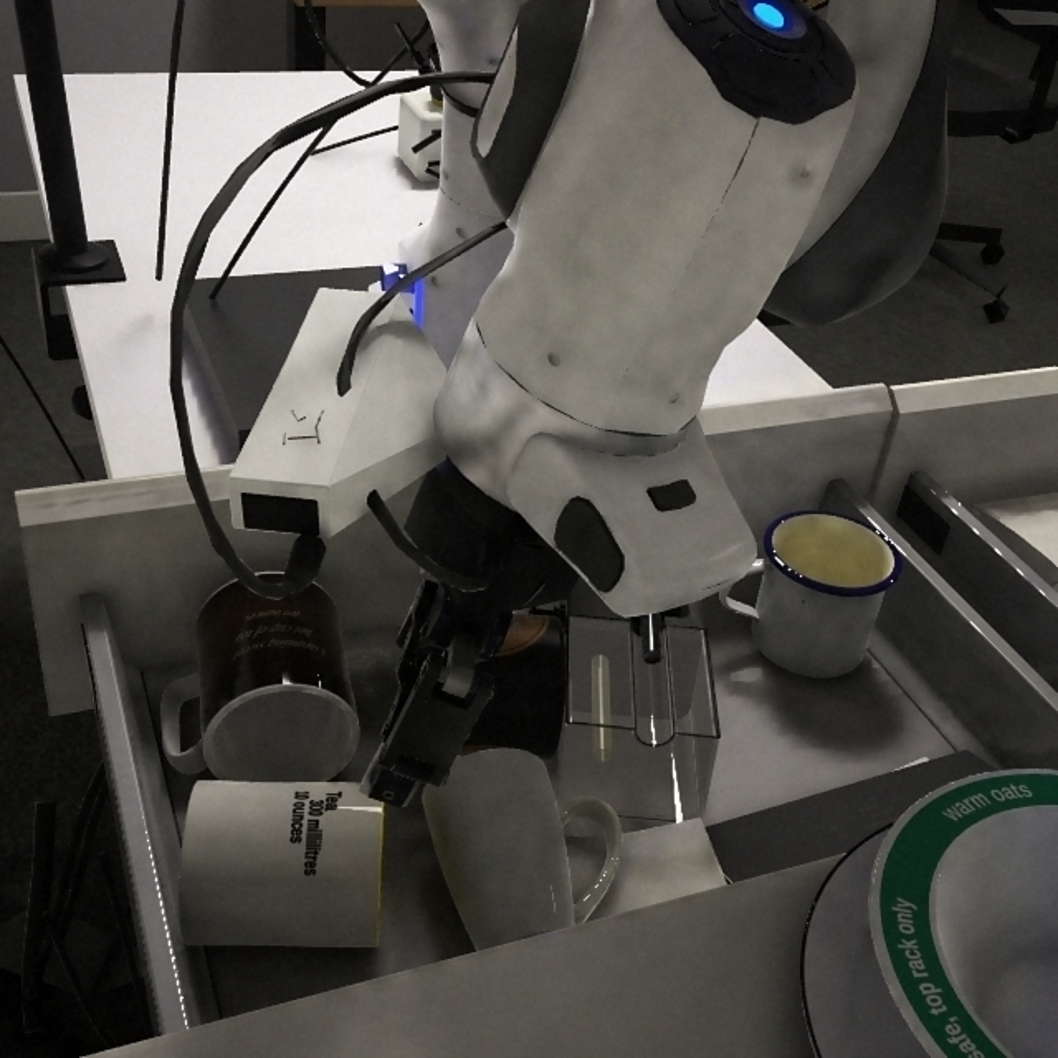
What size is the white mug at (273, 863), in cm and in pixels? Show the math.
True size ≈ 9.6 cm
Endpoints: (180, 862), (381, 865)
Size in pixels = √((381 - 180)² + (865 - 862)²) = 201 px
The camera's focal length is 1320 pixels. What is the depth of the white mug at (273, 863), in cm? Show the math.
Distance = focal length · true size / size in pixels = 1320 · 9.6 / 201 = 63.0 cm
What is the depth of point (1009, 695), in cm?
82.0
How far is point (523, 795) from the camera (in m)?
0.69
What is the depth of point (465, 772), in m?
0.70
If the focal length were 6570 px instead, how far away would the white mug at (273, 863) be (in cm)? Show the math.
Distance = focal length · true size / size in pixels = 6570 · 9.6 / 201 = 313.8 cm
